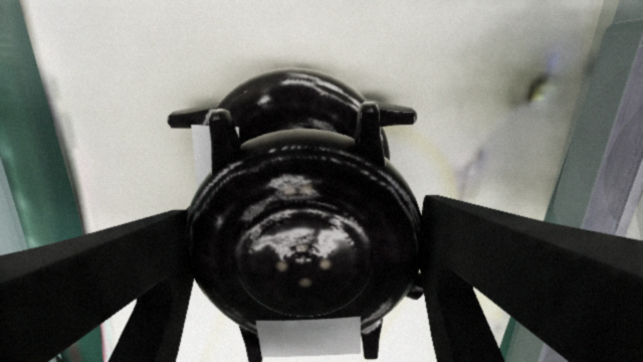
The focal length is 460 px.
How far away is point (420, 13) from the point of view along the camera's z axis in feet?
0.329

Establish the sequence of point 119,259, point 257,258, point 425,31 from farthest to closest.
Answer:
point 425,31 → point 257,258 → point 119,259

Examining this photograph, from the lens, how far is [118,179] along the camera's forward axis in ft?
0.386

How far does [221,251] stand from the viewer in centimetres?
8.1

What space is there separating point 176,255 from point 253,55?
0.049 meters

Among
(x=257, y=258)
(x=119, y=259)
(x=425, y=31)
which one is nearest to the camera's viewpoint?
(x=119, y=259)

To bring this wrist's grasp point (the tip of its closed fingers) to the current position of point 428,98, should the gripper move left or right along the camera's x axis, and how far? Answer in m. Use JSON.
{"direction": "right", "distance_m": 0.028}

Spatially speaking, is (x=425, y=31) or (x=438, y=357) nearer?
(x=438, y=357)

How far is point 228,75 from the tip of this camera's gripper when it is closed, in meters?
0.042

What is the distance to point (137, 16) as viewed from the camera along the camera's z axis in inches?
3.96

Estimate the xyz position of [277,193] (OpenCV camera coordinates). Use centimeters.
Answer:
(-0.7, 0.2, 7.6)

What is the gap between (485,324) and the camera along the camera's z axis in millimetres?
72

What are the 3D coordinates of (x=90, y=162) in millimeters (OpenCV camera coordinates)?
(-58, -5, 116)

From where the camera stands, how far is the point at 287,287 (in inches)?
3.30

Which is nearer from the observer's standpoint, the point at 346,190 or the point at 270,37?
the point at 346,190

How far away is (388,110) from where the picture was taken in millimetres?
100

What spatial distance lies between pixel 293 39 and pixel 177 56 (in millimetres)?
27

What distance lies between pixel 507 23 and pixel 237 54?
0.199ft

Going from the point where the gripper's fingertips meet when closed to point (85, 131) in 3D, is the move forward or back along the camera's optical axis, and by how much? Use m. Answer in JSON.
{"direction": "forward", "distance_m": 0.021}

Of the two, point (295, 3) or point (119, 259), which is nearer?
point (119, 259)

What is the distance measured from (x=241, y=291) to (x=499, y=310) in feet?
0.285

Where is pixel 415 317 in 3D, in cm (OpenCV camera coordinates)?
(2.8, 4.1, 13.8)

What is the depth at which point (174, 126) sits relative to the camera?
101mm

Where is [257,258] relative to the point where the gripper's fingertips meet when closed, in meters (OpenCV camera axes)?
(-0.008, 0.004, -0.010)

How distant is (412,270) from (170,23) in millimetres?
74

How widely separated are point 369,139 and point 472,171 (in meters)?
0.052

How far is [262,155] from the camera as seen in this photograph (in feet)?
0.248
